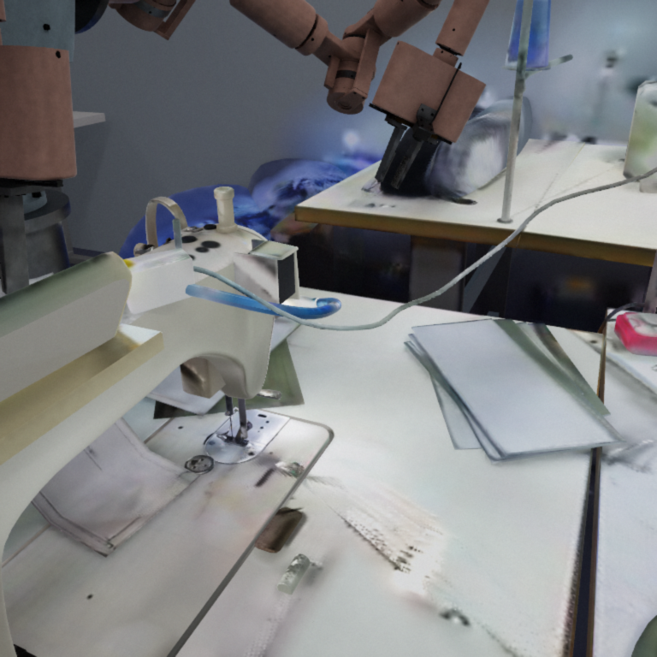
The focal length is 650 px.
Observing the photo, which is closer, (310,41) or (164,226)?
(310,41)

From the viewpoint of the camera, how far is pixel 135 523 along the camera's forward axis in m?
0.572

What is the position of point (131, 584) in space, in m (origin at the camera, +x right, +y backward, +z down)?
(-0.157, -0.514, 0.204)

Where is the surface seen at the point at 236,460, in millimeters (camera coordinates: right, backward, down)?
(-93, -654, 134)

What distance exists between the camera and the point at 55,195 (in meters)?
0.801

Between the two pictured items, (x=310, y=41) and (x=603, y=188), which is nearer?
(x=603, y=188)

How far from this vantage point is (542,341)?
0.867 metres

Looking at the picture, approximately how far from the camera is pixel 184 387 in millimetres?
606

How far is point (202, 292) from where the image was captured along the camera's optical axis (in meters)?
0.449

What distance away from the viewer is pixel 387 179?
1.598 m

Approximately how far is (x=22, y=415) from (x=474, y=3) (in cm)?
86.5

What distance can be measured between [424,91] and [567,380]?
1.561ft

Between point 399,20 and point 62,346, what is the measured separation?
883mm

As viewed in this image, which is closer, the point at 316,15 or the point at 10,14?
the point at 10,14

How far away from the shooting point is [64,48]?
713 mm

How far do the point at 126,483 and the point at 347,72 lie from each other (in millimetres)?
782

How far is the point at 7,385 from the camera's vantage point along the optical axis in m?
0.316

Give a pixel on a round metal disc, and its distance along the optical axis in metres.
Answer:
[204,464], 0.646 metres
